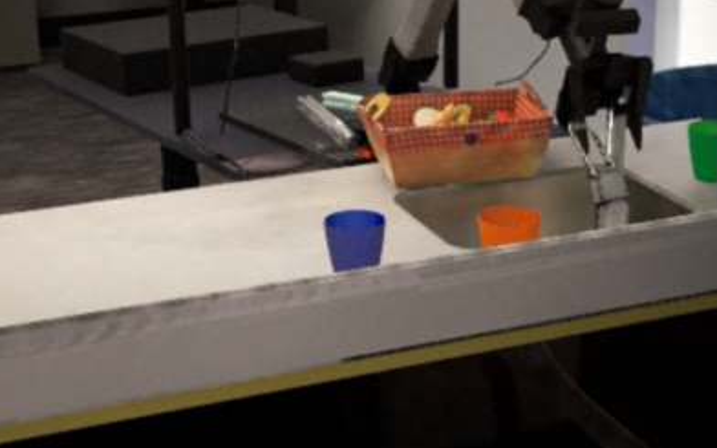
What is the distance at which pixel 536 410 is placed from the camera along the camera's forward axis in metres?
2.245

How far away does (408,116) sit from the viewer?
230.9cm

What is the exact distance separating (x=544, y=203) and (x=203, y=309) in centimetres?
84.9

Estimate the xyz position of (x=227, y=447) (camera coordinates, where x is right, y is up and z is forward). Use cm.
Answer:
(-14.6, -24.9, 166.6)

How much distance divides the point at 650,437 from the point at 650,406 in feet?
0.166

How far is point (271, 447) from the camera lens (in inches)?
66.41

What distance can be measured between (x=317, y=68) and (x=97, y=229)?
1.046m

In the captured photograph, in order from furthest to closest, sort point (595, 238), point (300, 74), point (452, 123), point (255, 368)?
1. point (300, 74)
2. point (452, 123)
3. point (595, 238)
4. point (255, 368)

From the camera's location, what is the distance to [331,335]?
162.9 centimetres

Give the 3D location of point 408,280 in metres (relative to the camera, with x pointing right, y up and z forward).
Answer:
(0.056, -0.063, 1.642)

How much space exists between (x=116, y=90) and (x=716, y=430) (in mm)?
1417

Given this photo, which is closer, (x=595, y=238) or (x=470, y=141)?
(x=595, y=238)

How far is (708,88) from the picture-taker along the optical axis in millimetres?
2994

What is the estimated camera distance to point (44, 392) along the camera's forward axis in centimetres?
152.9

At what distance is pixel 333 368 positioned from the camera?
65.04 inches

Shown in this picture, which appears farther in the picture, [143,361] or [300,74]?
[300,74]

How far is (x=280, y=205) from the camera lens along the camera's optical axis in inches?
83.99
